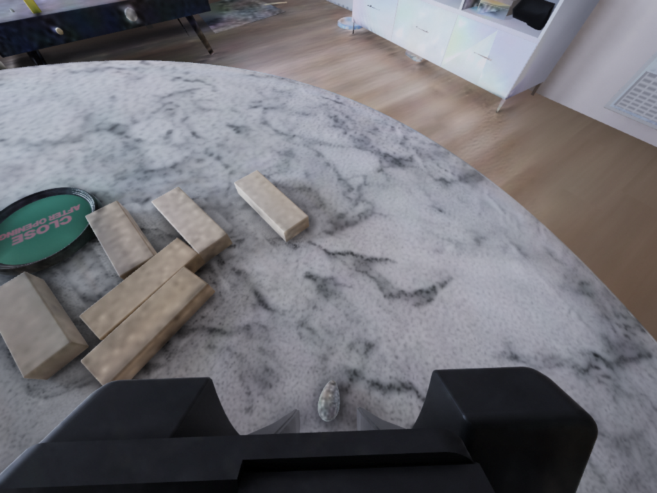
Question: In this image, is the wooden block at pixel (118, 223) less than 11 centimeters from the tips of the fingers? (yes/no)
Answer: no

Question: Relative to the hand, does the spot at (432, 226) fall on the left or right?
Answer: right

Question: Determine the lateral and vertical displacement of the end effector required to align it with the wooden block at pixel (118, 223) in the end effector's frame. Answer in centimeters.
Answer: 16.6 centimeters to the left and 8.9 centimeters up

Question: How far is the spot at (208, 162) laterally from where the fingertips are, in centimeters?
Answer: 12.2 centimeters to the left

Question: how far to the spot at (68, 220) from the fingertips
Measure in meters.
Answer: ~0.261 meters

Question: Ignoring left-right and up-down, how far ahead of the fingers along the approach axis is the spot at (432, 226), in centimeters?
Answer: ~10.9 centimeters

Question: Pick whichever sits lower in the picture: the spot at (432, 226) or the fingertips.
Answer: the fingertips

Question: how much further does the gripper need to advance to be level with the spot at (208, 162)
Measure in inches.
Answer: ~6.8 inches

